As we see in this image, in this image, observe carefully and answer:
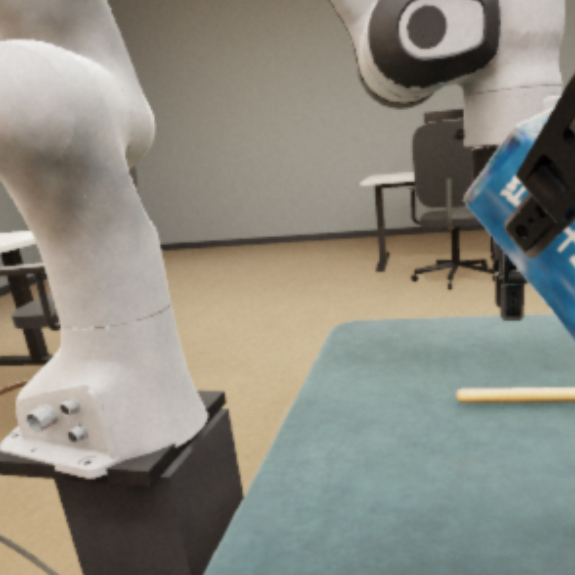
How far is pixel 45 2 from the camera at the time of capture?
48.6cm

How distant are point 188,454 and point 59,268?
8.91 inches

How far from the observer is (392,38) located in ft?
1.44

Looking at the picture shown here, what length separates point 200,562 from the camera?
0.57 m

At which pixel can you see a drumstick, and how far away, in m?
[511, 398], 0.554 m

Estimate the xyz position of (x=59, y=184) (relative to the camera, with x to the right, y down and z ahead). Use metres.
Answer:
(-0.182, -0.082, 0.452)

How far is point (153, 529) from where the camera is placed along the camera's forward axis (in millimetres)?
548

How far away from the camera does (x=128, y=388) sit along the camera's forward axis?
531 millimetres

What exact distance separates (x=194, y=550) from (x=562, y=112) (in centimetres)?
55.8

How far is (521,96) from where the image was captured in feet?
1.46

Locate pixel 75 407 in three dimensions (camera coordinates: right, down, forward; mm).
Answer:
(-205, 121, 534)

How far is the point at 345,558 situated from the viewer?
0.38m

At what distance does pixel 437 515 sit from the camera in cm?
40.6
